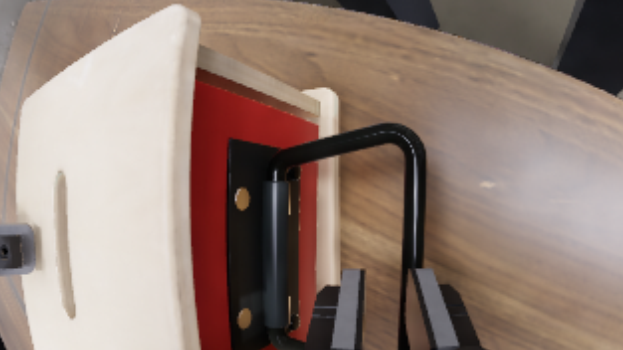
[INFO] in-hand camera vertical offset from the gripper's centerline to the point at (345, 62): up by 2.8in
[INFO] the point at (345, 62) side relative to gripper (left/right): left
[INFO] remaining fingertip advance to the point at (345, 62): 4.4in
